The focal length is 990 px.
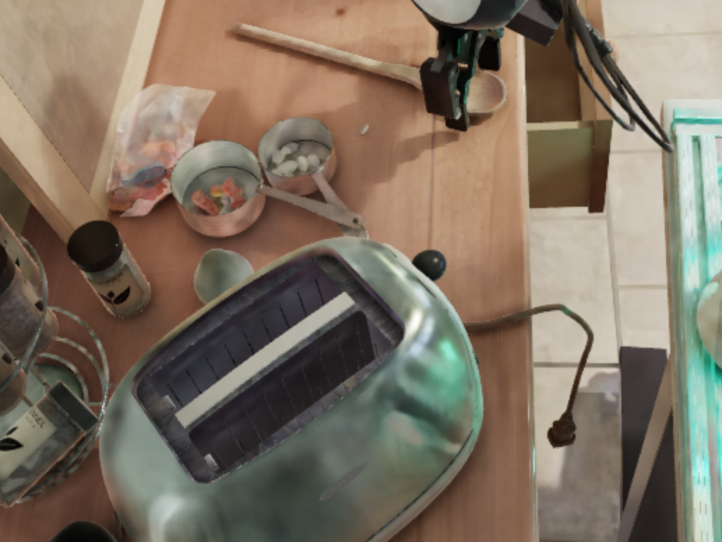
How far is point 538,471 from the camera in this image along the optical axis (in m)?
1.65

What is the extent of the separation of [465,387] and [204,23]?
571mm

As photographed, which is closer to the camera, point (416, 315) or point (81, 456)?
point (416, 315)

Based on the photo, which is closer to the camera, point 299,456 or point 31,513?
point 299,456

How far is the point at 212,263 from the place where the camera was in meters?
0.81

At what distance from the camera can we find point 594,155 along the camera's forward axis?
108.8 cm

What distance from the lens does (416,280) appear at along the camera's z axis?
0.65m

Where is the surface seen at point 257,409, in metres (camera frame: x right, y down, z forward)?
(-0.068, 0.091, 0.651)

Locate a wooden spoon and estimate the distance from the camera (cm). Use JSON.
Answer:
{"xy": [390, 71], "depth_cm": 97.0}

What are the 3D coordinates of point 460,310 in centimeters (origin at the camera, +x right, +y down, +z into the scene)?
(8.3, 3.3, 83.3)

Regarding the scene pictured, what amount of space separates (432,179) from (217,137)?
0.730 ft

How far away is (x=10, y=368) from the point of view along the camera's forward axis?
0.66 m

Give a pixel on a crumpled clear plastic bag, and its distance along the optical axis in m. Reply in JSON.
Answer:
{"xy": [141, 137], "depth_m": 0.942}

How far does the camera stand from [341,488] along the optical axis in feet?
2.06

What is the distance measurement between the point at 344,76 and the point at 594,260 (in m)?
0.98

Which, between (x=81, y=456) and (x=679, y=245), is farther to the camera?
(x=679, y=245)

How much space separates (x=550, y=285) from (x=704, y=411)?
0.98 m

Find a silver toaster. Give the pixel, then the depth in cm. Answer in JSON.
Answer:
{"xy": [367, 397], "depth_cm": 60.3}

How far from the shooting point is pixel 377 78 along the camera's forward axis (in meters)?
0.98

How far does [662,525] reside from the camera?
48.34 inches
